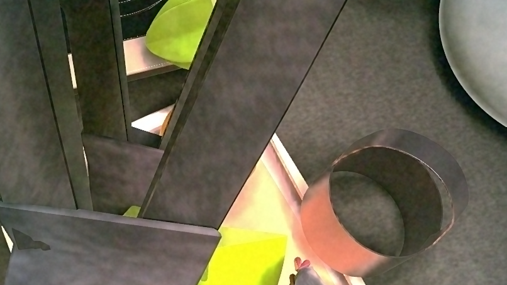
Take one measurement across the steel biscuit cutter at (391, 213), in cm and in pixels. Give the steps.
Real size ≈ 6.0 cm
Edges: (337, 157), (426, 249)
Apparent size = sqrt((426 - 337)^2 + (249 - 157)^2) = 128 px
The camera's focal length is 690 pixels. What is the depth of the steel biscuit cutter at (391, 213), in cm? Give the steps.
Distance from the camera = focal length * real size / apparent size = 690 * 6.0 / 128 = 32.3 cm
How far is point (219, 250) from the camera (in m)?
0.116
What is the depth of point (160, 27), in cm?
32.5
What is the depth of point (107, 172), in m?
0.144
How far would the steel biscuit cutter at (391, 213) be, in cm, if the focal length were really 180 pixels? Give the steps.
Distance from the camera = focal length * real size / apparent size = 180 * 6.0 / 128 = 8.4 cm
